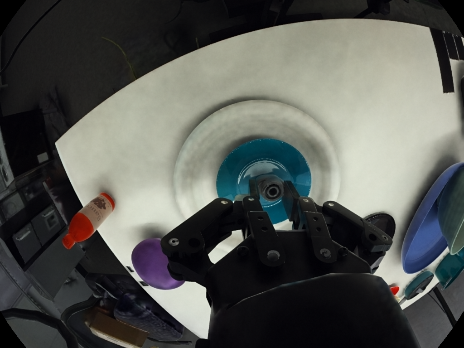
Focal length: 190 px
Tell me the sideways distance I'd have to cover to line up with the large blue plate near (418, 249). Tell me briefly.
Around 36.9cm right.
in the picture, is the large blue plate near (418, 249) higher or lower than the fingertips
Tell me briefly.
The large blue plate near (418, 249) is lower in the picture.
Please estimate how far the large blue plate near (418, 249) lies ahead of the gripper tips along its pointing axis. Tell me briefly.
Around 1.9cm forward.
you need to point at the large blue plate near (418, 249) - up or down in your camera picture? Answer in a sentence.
Shift down, then it points at the large blue plate near (418, 249).
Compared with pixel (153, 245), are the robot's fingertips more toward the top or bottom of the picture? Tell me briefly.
The robot's fingertips are nearer the top of the picture than pixel (153, 245).
